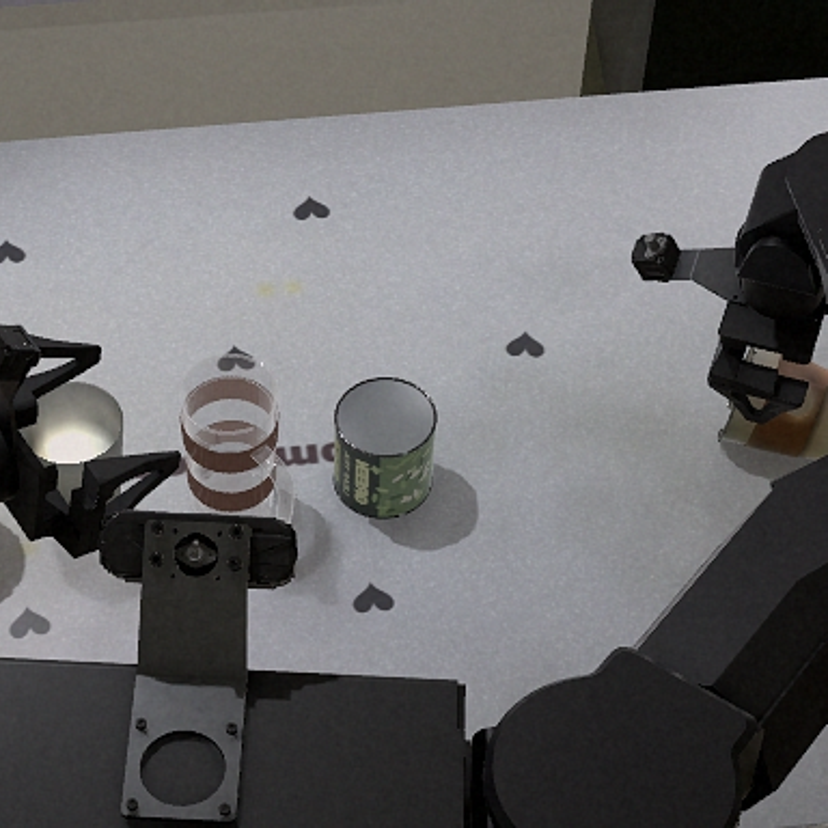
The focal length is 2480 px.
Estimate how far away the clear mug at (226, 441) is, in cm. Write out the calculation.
True size ≈ 6.6 cm
Opposite edges: (185, 446), (277, 435)
Size in the image = sqrt((277 - 185)^2 + (446 - 435)^2) = 93 px
Distance from the camera = focal length * true size / size in the image = 2480 * 6.6 / 93 = 176.0 cm
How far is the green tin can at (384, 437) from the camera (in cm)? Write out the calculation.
True size ≈ 10.5 cm
Opposite edges: (382, 519), (387, 377)
Size in the image = sqrt((387 - 382)^2 + (519 - 377)^2) = 142 px
Distance from the camera = focal length * true size / size in the image = 2480 * 10.5 / 142 = 183.4 cm
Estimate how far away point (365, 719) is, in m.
1.16
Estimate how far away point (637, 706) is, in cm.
117.3
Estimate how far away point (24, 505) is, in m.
1.52
